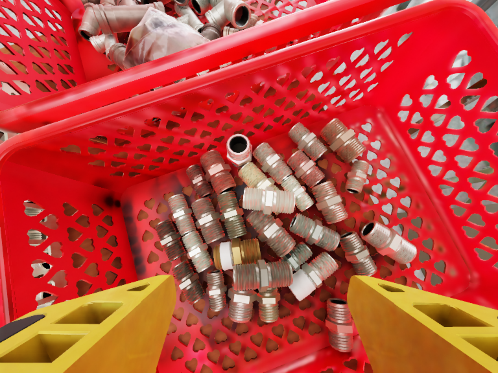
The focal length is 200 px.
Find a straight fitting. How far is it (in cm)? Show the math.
Location: (312, 173)
Endpoints: (291, 155), (318, 181)
Size in pixels = sqrt((318 - 291)^2 + (181 - 155)^2) = 37 px
Real size ≈ 3.5 cm
Distance = focal length * real size / size in pixels = 200 * 3.5 / 37 = 18.9 cm
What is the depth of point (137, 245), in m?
0.195
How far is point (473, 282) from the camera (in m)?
0.181
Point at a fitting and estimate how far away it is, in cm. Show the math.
Location: (297, 131)
Endpoints: (292, 127), (320, 155)
Size in pixels = sqrt((320 - 292)^2 + (155 - 127)^2) = 40 px
Real size ≈ 4.0 cm
Distance = focal length * real size / size in pixels = 200 * 4.0 / 40 = 20.0 cm
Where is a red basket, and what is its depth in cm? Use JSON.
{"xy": [61, 175], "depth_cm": 15.1}
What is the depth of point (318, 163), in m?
0.211
